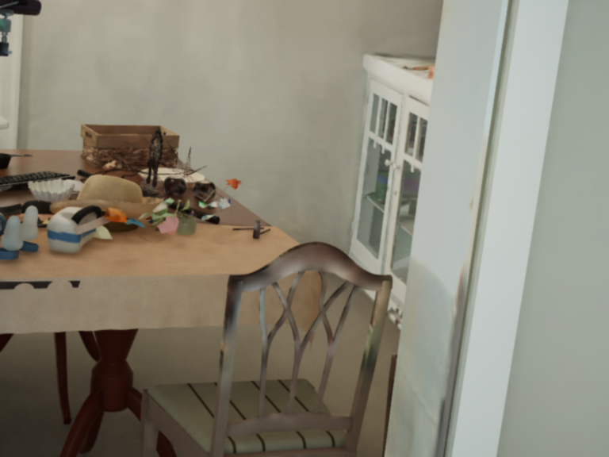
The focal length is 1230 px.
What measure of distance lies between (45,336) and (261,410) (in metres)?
2.098

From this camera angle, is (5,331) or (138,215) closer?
(5,331)

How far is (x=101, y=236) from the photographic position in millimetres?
3331

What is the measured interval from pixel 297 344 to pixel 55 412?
1522mm

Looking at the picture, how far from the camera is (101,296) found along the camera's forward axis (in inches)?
119.10

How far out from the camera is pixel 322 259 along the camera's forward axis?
2777mm

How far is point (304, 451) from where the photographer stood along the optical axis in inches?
117.45

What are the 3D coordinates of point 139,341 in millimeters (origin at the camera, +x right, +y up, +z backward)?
(-653, -446, -4838)

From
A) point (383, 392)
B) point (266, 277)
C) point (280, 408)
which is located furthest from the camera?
point (383, 392)

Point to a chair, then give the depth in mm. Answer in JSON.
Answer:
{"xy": [200, 419], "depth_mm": 3050}

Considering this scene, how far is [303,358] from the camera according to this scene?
4.860 metres

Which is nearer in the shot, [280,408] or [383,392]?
[280,408]

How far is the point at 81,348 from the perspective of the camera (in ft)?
15.393

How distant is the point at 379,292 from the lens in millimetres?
2875

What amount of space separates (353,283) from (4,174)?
64.62 inches

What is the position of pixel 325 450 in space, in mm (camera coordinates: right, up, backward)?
(51, -543, -3001)

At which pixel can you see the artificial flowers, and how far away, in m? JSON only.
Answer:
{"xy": [179, 221], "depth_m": 3.466}

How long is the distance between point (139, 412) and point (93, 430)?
0.269 meters

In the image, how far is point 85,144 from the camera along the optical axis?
14.279ft

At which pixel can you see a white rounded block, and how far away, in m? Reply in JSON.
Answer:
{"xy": [63, 236], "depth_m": 3.157}
